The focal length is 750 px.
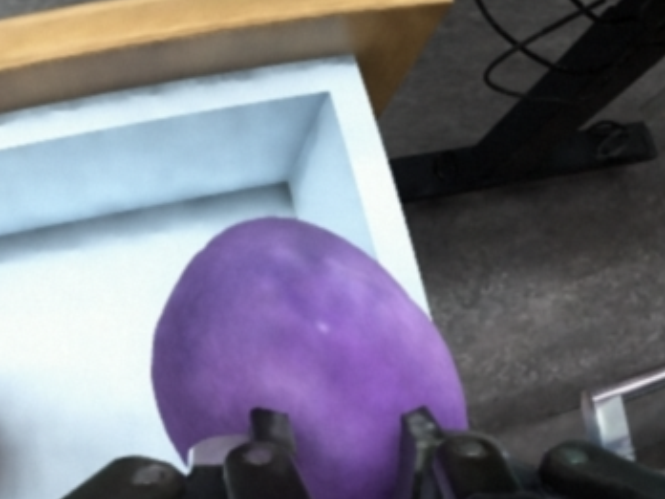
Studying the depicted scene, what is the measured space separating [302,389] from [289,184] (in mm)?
211

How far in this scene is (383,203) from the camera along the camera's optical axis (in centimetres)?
25.4

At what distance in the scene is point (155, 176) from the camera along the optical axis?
0.296 metres

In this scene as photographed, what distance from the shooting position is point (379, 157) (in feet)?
0.845

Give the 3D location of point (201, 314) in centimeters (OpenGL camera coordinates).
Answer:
(-2.7, -1.4, -15.4)

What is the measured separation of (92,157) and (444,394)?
0.537 ft

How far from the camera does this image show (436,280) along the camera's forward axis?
1.131 meters

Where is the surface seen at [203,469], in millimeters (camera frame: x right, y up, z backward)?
(-22, -38, -125)

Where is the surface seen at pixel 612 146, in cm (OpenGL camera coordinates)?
(46.1, 16.5, -116.9)

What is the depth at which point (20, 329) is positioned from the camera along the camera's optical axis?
303 millimetres

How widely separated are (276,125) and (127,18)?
0.076 meters

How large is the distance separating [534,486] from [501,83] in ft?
3.936

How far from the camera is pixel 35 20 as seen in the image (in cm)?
21.3

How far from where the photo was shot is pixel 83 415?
0.987ft

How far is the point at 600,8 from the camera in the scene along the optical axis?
1354 millimetres

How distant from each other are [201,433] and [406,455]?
0.043m

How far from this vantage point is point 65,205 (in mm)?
299
